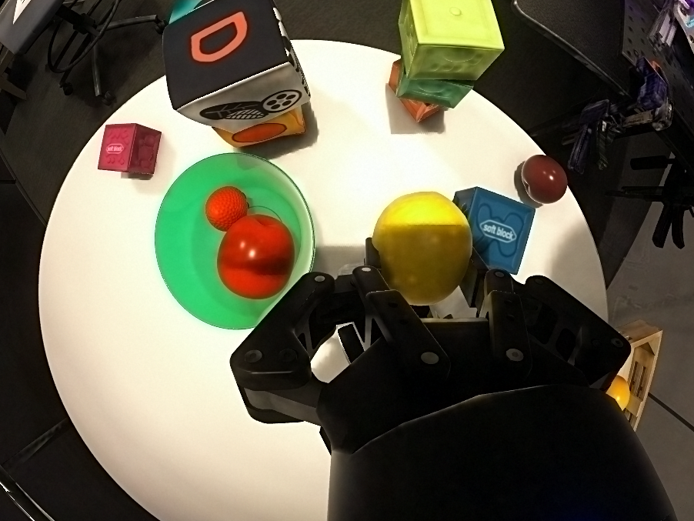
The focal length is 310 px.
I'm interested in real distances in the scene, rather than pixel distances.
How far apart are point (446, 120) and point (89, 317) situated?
56.1cm

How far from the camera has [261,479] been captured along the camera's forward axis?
0.384 metres

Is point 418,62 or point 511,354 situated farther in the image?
point 418,62

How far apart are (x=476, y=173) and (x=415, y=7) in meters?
0.202

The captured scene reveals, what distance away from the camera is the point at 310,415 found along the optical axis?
7.9 cm

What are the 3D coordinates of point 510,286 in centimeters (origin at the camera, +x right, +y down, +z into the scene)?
(6.7, 1.0, 11.4)

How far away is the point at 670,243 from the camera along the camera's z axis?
75.7cm

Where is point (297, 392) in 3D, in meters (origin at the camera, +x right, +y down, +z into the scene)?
(-0.014, 0.037, 0.081)

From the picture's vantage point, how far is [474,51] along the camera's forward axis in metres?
0.148

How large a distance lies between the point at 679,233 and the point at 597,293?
0.694ft

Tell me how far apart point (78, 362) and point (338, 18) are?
130.4cm

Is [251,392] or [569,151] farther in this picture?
[569,151]

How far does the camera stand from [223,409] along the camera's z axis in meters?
0.364

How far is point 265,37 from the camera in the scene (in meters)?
0.145

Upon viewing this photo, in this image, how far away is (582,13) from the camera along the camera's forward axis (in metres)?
0.208

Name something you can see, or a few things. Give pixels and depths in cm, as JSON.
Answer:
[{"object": "chair", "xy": [93, 49], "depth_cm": 81.6}, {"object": "box", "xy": [250, 70], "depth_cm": 15.0}, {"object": "dark green block", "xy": [444, 94], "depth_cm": 22.1}, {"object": "light green block", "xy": [463, 31], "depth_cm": 13.8}, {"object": "dark red plum", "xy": [543, 171], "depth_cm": 24.9}, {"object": "red fruit", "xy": [262, 251], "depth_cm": 25.1}]

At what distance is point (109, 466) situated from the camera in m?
0.418

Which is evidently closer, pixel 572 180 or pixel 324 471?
pixel 324 471
